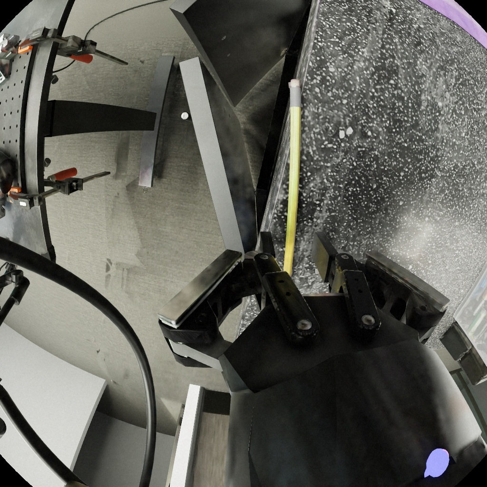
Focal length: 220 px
Q1. How far must the jaws travel forward to reach the level of the yellow pencil? (Unit: cm)
A1. Looks like 0.5 cm.

Q2. Which vertical adjustment, up or down in the camera picture, aims the jaws straight at the yellow pencil?
A2. Direction: up.

Q3. Right or left: which way to slide the gripper toward the surface at (35, 131)?
A3. For the surface at (35, 131), it's left.

Q4. Which way should the end effector shift to line up with the surface at (319, 291), left or right?
A4. Pretty sure it's right.

